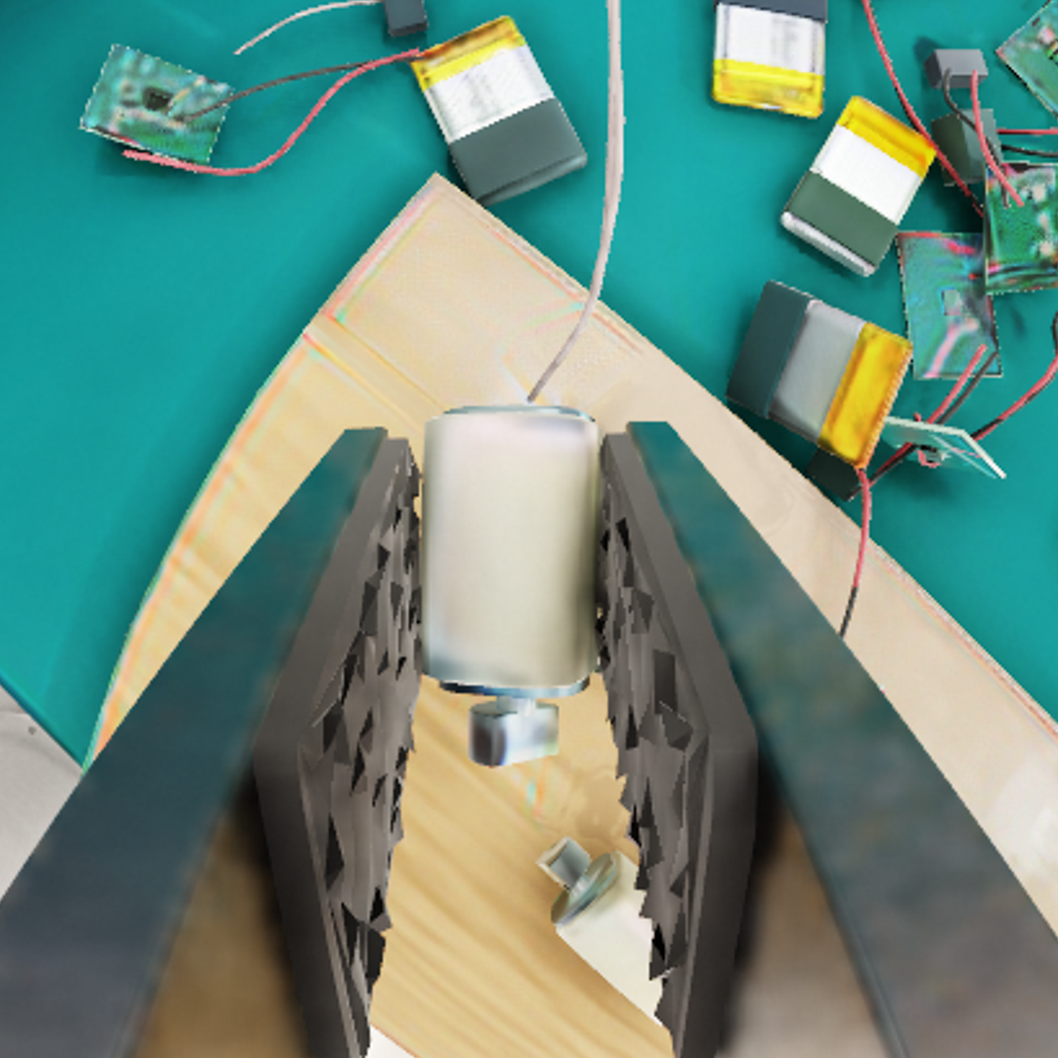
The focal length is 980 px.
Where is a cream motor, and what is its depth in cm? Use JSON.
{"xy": [531, 466], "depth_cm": 8.3}
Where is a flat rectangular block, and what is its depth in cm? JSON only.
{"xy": [474, 97], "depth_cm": 15.3}
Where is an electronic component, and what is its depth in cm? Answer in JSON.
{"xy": [839, 404], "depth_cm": 14.3}
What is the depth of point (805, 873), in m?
0.033
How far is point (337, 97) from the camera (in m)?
0.157
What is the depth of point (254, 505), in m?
0.153
